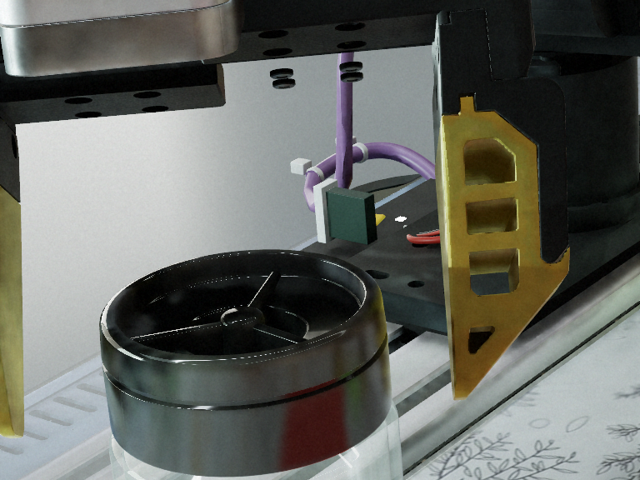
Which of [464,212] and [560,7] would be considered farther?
[560,7]

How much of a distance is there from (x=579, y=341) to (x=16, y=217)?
0.28 meters

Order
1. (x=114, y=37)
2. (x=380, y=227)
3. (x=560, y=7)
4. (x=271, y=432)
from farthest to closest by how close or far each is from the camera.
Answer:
(x=380, y=227) > (x=560, y=7) > (x=271, y=432) > (x=114, y=37)

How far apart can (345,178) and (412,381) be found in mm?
117

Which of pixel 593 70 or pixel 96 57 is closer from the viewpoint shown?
pixel 96 57

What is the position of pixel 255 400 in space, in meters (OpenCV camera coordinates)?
(-0.012, 0.031, 0.373)

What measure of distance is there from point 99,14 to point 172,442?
0.09 meters

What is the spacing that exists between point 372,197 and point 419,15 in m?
0.31

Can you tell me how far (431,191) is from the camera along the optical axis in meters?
0.77

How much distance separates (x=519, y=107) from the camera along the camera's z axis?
0.40 meters

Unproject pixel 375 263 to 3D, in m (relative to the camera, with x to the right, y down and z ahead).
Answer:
(0.020, 0.008, 0.684)

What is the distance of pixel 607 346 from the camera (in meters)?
0.64

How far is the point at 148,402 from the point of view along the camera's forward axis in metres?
0.38

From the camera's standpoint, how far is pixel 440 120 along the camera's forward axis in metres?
0.41

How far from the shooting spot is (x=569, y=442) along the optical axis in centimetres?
58.3

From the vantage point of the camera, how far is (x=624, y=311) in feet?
2.27

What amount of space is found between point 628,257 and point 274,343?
35.2 cm

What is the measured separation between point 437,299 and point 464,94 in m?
0.26

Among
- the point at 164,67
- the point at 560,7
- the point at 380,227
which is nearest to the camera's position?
the point at 164,67

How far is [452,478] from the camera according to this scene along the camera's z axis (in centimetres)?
56.8

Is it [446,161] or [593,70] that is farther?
[593,70]

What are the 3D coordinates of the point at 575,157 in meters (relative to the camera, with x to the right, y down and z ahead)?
(0.091, -0.029, 0.690)

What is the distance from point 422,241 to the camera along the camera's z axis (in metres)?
0.69
